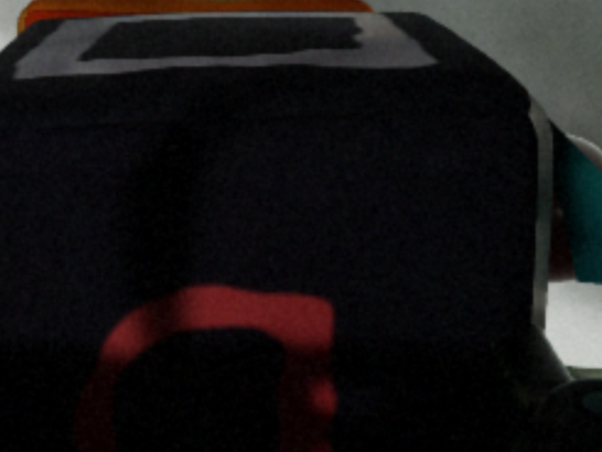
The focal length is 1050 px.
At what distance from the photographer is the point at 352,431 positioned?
0.135 metres

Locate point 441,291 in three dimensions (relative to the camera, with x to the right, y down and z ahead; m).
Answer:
(0.017, 0.008, 0.130)

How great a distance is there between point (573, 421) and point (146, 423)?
5.3 cm

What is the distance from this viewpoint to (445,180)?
0.416 ft

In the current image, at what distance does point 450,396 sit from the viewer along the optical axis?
0.135m

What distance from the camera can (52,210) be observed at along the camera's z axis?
0.407ft

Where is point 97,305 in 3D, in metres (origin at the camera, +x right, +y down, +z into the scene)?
(-0.025, 0.010, 0.128)

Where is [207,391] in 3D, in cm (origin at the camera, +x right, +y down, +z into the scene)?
(-1.2, 2.0, 13.2)

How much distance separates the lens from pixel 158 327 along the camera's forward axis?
0.424ft

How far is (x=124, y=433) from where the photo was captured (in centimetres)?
13.3

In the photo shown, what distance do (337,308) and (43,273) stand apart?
0.036 metres

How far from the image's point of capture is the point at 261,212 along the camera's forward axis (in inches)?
4.96

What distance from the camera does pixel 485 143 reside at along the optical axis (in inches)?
4.98

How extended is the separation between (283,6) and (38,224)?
0.365ft

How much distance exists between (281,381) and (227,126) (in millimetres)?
33

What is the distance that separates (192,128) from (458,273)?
1.45 inches

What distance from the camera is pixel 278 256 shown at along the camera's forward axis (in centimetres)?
12.8
